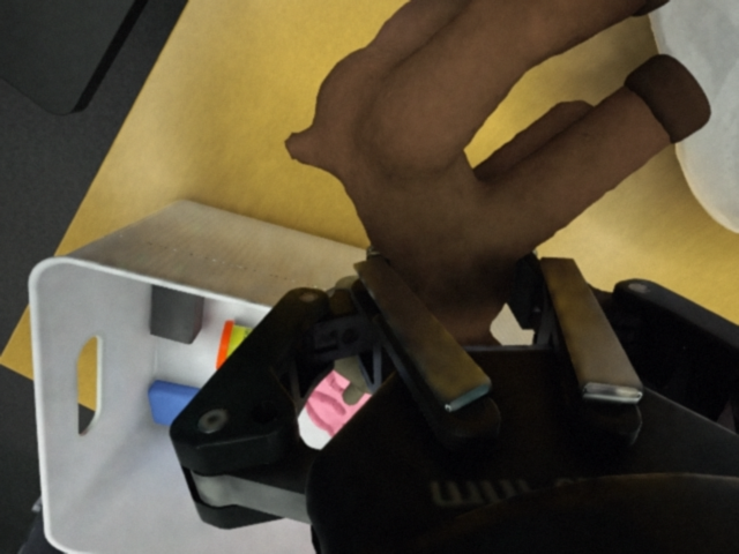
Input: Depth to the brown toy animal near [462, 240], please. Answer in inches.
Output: Looks like 5.2 in.
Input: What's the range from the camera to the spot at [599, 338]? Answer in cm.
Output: 8.4 cm or so.
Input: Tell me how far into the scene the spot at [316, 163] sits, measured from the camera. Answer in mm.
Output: Close to 138 mm.
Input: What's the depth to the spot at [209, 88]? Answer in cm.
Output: Its depth is about 33.3 cm.
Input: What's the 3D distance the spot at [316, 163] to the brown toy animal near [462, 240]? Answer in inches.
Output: Just about 2.2 in.
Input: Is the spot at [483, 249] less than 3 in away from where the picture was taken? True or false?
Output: False.
